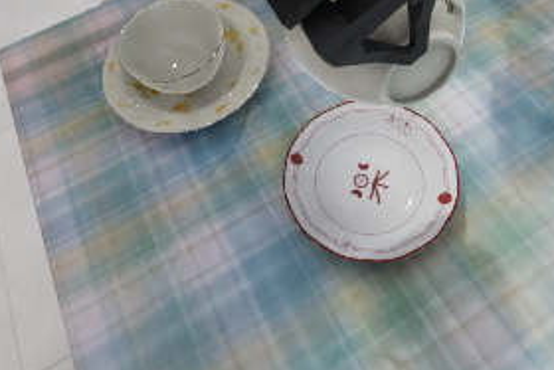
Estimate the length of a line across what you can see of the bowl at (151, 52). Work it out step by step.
Physical size ≈ 12.5 cm
Edges: (116, 45), (223, 45)
Size in the image = 223 − 116 = 107 px
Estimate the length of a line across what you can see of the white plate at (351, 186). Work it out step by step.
Physical size ≈ 18.2 cm
Edges: (282, 182), (459, 182)
Size in the image = 459 − 282 = 177 px
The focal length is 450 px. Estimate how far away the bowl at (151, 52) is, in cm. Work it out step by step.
Distance from the camera = focal length × physical size ÷ size in the image = 450 × 12.5 ÷ 107 = 52.6 cm
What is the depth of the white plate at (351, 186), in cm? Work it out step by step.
Distance from the camera = focal length × physical size ÷ size in the image = 450 × 18.2 ÷ 177 = 46.3 cm
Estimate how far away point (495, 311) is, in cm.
42.2
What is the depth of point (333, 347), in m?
0.419
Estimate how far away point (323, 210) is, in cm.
47.4
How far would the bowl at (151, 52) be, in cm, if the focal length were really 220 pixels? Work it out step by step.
Distance from the camera = focal length × physical size ÷ size in the image = 220 × 12.5 ÷ 107 = 25.7 cm
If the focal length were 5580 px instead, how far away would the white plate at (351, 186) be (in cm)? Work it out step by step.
Distance from the camera = focal length × physical size ÷ size in the image = 5580 × 18.2 ÷ 177 = 573.8 cm
